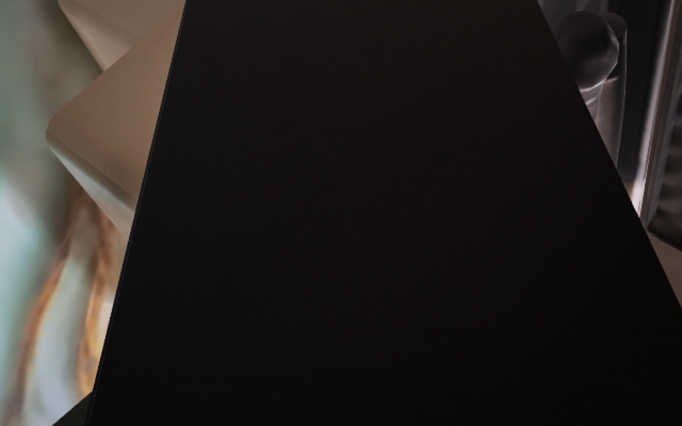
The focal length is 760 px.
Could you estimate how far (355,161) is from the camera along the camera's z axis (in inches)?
2.86

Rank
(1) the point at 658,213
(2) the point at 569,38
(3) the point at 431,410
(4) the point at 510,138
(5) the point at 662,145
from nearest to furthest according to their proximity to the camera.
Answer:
(3) the point at 431,410 < (4) the point at 510,138 < (2) the point at 569,38 < (5) the point at 662,145 < (1) the point at 658,213

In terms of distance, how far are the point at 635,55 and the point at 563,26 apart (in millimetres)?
144

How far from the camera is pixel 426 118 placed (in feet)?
0.253

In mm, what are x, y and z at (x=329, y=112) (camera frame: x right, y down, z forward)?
(-1, -10, 79)

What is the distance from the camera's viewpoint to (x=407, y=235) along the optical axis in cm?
6.5

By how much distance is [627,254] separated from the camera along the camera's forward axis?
2.46 inches

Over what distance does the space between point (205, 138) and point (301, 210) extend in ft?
0.049

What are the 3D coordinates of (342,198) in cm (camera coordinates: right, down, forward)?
(0.0, -0.1, 6.9)

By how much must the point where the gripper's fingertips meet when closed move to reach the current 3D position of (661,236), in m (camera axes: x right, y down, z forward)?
(0.348, 0.004, 0.733)

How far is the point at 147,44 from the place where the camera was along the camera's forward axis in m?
0.387

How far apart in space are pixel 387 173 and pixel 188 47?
0.108 ft

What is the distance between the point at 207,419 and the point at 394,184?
2.8 cm

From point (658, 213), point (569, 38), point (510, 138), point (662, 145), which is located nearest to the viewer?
point (510, 138)

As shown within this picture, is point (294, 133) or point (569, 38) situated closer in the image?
point (294, 133)

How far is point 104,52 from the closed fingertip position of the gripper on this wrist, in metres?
0.402

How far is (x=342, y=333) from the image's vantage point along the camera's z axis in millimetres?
58

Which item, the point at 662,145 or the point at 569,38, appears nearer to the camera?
the point at 569,38

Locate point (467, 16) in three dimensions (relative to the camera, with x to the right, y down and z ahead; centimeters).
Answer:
(1.5, -2.4, 9.2)

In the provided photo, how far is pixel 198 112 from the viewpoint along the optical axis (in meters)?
0.080

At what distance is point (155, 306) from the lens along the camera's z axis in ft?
0.199

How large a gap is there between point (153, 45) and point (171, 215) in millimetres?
337

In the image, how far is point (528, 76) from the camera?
0.082 metres

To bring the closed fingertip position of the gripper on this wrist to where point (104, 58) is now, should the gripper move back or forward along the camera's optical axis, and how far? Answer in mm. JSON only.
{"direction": "forward", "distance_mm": 365}

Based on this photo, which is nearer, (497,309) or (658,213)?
(497,309)

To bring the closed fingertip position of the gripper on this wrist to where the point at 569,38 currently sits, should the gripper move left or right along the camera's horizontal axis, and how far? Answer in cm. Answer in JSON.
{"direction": "right", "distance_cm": 15.7}
